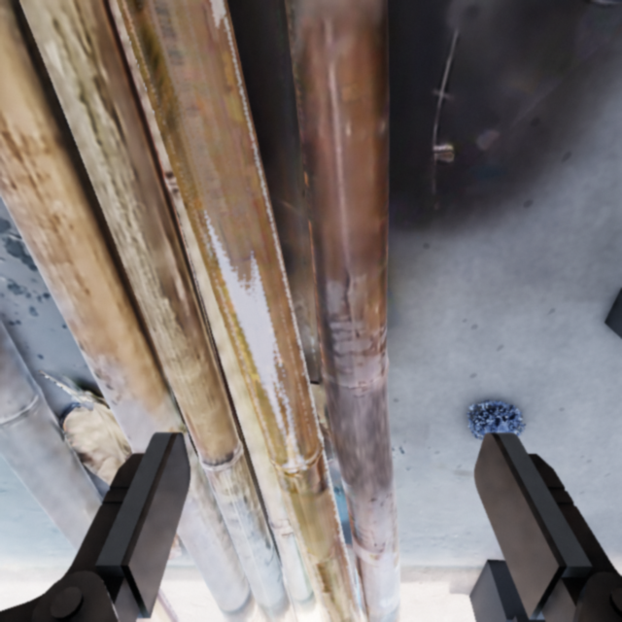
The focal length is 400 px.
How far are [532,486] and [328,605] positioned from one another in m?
0.748

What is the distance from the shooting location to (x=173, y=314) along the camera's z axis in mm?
414

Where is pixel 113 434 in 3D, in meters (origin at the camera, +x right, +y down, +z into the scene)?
(-0.275, 0.173, 0.562)

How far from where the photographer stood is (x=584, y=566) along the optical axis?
8.0cm

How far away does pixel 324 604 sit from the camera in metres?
0.689

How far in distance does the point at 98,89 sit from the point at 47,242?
141 mm

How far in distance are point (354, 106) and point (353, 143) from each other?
26 millimetres

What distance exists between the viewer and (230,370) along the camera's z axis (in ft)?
1.539

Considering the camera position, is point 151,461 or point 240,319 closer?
point 151,461

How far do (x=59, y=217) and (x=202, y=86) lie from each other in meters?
0.183

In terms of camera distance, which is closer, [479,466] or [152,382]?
[479,466]

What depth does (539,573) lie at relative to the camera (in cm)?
8.7

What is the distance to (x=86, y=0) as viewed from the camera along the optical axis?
0.952ft

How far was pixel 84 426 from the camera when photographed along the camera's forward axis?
589mm

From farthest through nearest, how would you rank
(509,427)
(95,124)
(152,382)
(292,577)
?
(292,577)
(509,427)
(152,382)
(95,124)

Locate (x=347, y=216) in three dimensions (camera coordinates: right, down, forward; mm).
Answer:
(31, -81, 343)

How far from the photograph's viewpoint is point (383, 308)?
40.9 cm
